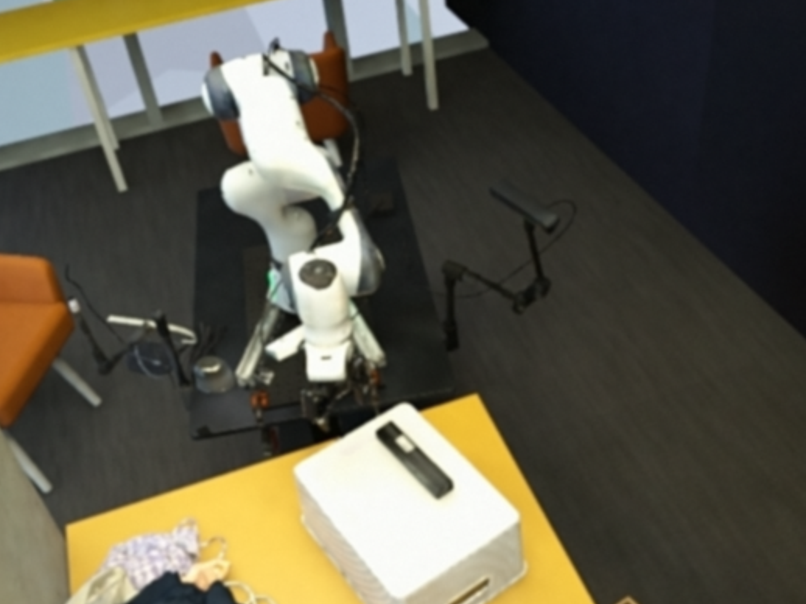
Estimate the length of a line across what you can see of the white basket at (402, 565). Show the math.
Physical size ≈ 32.4 cm
Edges: (341, 573), (476, 470)
Apparent size = √((476 − 341)² + (573 − 470)²) = 170 px
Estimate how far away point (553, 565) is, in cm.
174.5
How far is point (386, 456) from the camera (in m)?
1.79
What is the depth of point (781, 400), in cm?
293.0
